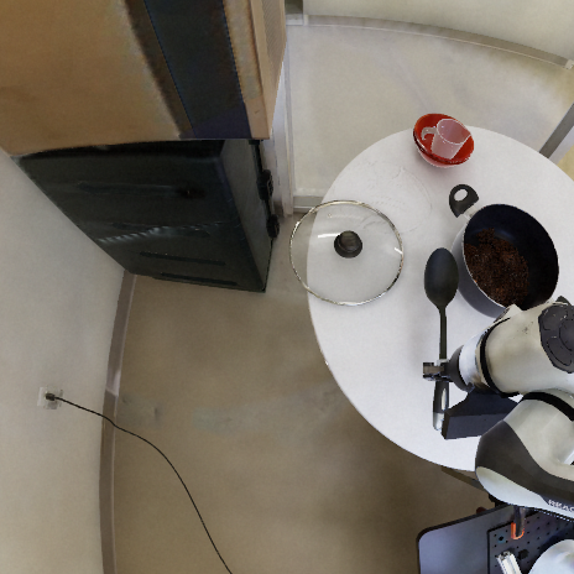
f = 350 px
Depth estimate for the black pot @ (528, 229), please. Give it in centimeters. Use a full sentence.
In this image, the depth of the black pot @ (528, 229) is roughly 66.4 cm.

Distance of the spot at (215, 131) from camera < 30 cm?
Nope.

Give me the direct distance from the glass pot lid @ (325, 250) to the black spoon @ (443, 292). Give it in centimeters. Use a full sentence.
The glass pot lid @ (325, 250) and the black spoon @ (443, 292) sit about 25.3 cm from each other.

